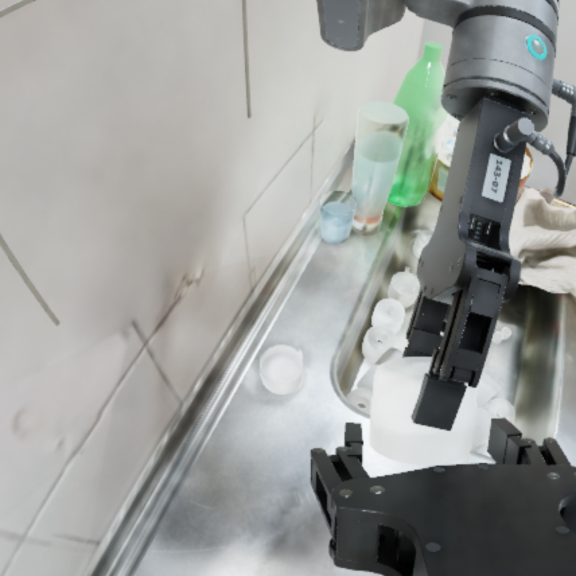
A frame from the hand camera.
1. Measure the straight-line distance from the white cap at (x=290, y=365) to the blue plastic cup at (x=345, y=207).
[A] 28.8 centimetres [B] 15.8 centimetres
A
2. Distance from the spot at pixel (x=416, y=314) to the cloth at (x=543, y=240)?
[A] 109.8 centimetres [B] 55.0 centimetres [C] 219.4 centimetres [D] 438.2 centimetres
B
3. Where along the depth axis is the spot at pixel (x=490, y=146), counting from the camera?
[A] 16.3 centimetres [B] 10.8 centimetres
A
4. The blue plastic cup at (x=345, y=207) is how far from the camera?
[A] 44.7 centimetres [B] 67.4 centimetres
B
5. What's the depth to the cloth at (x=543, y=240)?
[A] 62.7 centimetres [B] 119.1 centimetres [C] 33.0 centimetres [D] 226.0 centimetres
A
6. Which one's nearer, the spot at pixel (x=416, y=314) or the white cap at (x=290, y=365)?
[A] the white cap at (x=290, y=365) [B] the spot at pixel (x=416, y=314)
B
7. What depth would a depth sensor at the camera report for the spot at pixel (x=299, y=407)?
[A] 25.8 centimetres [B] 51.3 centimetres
B
